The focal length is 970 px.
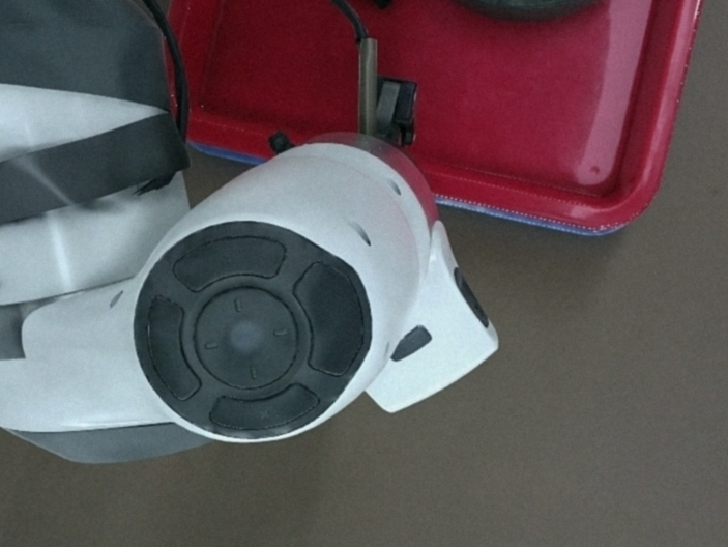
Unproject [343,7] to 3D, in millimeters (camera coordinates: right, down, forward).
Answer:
(-10, -124, 452)

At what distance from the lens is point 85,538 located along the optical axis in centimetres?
70.8

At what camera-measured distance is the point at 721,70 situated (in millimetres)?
670

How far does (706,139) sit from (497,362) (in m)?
0.21

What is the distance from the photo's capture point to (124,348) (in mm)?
300

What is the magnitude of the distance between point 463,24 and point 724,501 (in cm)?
36.9

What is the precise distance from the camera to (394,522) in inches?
26.90

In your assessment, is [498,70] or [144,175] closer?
[144,175]

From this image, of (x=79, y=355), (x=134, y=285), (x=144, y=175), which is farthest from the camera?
(x=144, y=175)

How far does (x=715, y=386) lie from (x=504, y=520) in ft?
0.56

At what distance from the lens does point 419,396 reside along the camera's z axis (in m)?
0.45

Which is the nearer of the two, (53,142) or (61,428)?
(53,142)

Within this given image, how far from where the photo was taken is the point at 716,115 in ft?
2.19

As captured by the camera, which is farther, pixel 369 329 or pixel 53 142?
pixel 53 142

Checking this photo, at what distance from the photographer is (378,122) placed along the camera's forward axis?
1.708 ft

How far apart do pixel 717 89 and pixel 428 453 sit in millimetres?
323

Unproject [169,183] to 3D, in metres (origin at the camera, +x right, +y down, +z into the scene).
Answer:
(-0.070, -0.032, 0.348)

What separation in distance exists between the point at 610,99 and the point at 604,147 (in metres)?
0.03

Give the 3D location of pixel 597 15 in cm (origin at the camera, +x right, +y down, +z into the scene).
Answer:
(15.1, -16.8, 63.1)

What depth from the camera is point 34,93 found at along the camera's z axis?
31.8 cm

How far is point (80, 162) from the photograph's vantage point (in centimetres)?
32.2

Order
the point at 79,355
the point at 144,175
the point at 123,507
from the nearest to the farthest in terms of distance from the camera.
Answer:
the point at 79,355 → the point at 144,175 → the point at 123,507

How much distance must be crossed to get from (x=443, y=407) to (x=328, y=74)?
0.803 feet
